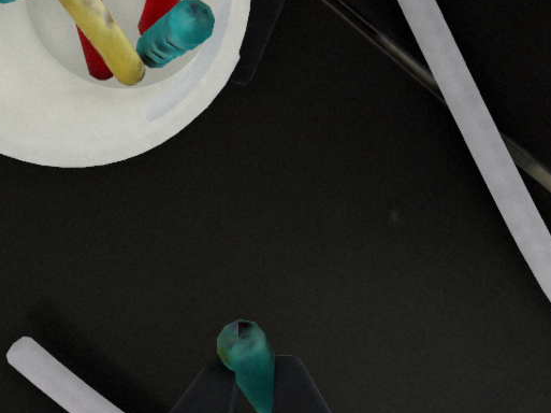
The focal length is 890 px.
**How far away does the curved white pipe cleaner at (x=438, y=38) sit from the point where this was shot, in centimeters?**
Estimated at 18.2cm.

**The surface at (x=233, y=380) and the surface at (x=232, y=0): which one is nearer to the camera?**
It looks like the surface at (x=233, y=380) is nearer.

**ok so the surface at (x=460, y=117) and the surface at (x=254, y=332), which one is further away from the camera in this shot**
The surface at (x=460, y=117), it's more distant.

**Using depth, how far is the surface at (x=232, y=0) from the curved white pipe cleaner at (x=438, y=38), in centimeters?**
I get 5.6cm.

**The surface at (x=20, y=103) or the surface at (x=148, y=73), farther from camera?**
My answer is the surface at (x=148, y=73).

